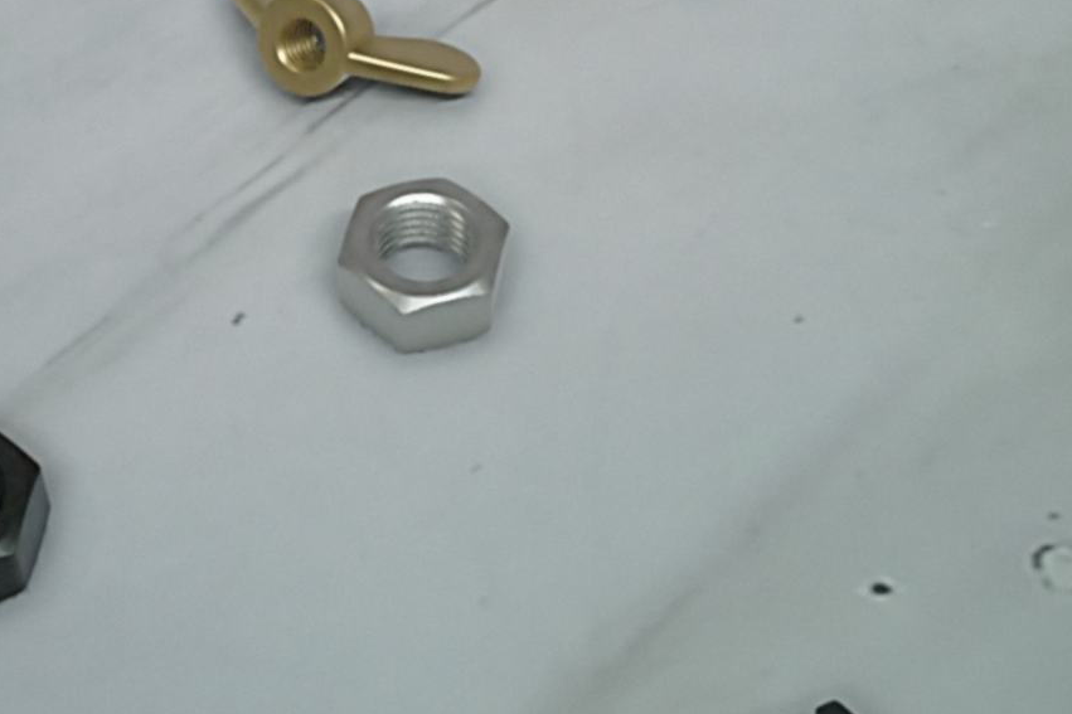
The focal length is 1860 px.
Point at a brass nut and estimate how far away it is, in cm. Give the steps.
Pixel: (277, 18)
Opposite edges: (249, 19), (471, 89)
Apparent span = sqrt((471 - 249)^2 + (89 - 19)^2) = 233 px
True span: about 3.9 cm
Depth = focal length * true span / apparent span = 1860 * 3.9 / 233 = 31.1 cm
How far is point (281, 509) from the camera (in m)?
0.259
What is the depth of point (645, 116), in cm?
30.7
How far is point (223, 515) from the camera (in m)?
0.259
